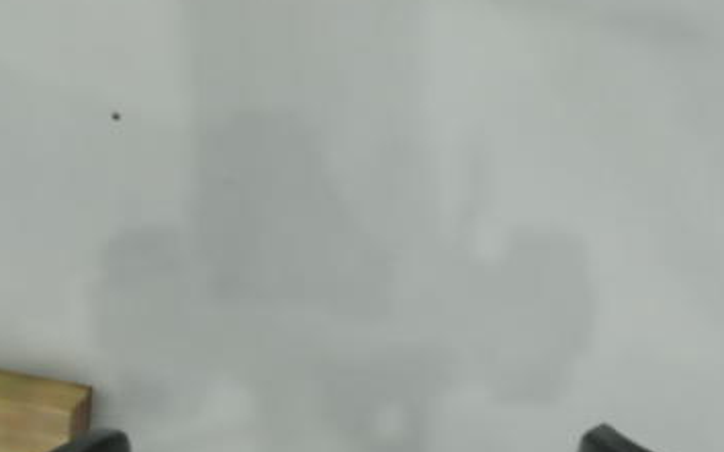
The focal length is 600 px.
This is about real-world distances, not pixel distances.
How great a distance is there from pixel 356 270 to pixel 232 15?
77 millimetres

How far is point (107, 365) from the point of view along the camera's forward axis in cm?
18.7

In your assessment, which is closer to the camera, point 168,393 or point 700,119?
point 700,119

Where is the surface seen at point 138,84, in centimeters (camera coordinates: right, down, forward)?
(-6.0, -3.8, 16.2)

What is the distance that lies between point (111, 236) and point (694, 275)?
172 mm

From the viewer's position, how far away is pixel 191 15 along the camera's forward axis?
157 mm

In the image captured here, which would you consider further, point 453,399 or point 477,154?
point 453,399

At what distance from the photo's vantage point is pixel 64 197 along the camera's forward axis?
0.563 ft

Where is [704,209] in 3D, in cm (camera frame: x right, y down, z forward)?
(9.8, -0.5, 16.8)

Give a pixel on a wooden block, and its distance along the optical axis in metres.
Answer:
(17,408), 0.173 metres

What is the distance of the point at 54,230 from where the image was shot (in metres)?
0.174

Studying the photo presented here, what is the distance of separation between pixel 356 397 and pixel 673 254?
0.344 feet

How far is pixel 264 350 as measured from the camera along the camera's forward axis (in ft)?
0.604

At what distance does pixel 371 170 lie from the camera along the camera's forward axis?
0.167 metres

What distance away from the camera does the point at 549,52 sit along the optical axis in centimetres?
15.8

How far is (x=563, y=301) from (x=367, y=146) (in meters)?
0.075

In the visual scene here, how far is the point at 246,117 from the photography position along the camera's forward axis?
16.4cm
